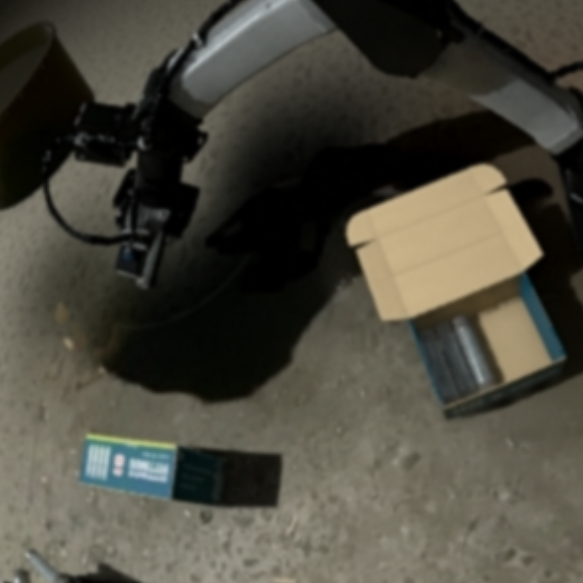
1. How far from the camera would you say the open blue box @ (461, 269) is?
Somewhere near 54.7cm.
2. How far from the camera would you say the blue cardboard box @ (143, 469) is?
Somewhere near 53.5cm.
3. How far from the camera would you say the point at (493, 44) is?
Somewhere near 41.4cm.
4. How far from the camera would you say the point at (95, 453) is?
Somewhere near 56.7cm.
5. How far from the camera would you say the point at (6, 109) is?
Somewhere near 87.8cm.
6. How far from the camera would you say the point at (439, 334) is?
Somewhere near 57.1cm.
